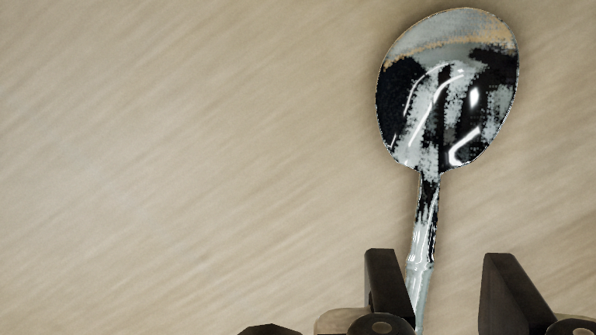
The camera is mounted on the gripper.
distance the point at (189, 106) to the silver spoon at pixel (446, 89) (centimetres): 6.8
distance the point at (479, 36) to the point at (428, 184) (centimetres): 4.3
distance the point at (251, 311) to the point at (454, 153) (centimetres): 8.0
distance the point at (320, 211) to the point at (579, 122) (centimetres): 7.4
